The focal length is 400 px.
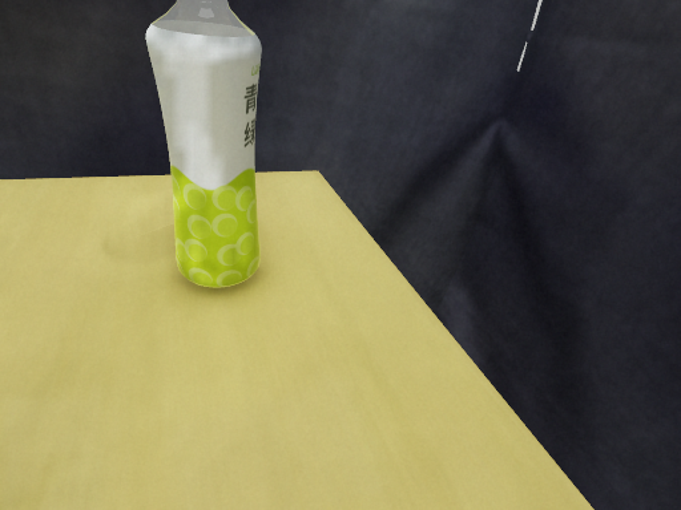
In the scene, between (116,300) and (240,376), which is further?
(116,300)

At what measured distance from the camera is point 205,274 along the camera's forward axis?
295mm

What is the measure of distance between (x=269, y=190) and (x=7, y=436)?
32.9 centimetres

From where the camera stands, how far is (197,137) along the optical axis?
0.241m

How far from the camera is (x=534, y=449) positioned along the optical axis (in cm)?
22.0

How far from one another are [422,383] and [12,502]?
0.209 metres

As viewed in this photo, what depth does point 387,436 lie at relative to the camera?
218mm

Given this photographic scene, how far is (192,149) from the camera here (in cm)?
24.6

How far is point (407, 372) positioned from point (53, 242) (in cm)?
30.6

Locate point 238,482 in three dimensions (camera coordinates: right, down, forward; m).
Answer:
(-0.048, 0.107, 0.189)

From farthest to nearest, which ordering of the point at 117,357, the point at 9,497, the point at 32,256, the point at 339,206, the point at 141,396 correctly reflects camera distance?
the point at 339,206, the point at 32,256, the point at 117,357, the point at 141,396, the point at 9,497

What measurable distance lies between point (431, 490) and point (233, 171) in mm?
214

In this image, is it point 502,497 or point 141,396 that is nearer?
point 502,497

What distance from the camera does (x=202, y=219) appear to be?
272 millimetres

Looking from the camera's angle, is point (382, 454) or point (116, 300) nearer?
point (382, 454)

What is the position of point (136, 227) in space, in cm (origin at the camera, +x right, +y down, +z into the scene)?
(-18.8, -2.5, 37.0)

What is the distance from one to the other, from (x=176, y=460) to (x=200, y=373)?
53 millimetres

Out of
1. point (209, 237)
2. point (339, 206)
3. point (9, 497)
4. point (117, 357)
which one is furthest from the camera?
point (339, 206)

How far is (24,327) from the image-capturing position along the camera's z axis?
0.255 meters

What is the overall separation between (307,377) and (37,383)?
149 millimetres

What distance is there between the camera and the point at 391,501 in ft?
0.621

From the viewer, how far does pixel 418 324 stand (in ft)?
0.977

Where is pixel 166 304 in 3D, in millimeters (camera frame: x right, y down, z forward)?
(-124, 36, 287)
